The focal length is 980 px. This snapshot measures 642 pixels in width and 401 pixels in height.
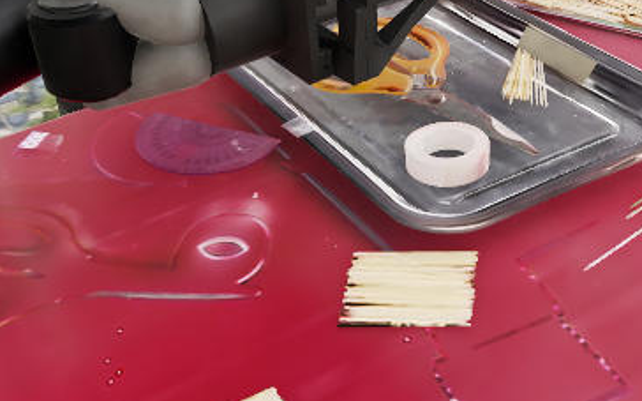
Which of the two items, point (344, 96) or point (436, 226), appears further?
point (344, 96)

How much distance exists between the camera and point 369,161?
1.965ft

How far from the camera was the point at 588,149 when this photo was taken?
59.1cm

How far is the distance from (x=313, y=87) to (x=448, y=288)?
22.9 cm

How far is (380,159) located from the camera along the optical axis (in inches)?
23.61

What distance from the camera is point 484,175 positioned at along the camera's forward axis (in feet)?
1.888

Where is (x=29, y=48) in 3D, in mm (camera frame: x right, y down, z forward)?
(-164, -85, 544)

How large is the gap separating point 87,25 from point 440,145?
0.728 ft

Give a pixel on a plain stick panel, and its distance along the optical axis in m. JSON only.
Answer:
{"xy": [395, 285], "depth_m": 0.503}

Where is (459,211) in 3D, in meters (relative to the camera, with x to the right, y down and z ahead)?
(0.077, 0.006, 0.551)

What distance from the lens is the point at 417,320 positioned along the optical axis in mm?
480

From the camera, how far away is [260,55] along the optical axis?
1.814ft

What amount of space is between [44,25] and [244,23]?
105mm

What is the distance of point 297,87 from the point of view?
0.682 meters

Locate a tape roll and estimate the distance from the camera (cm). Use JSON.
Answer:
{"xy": [424, 172], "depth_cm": 56.8}

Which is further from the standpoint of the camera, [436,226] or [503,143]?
[503,143]

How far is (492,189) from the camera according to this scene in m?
0.565

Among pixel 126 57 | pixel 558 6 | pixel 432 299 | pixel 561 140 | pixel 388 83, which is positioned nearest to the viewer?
pixel 432 299

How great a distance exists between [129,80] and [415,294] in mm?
197
